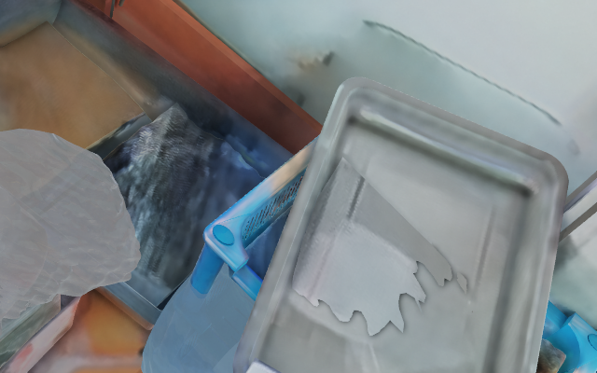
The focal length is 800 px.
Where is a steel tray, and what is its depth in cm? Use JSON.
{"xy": [509, 197], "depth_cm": 71.2}
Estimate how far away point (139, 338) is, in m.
0.895
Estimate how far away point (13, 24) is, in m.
0.956
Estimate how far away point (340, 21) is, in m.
0.837
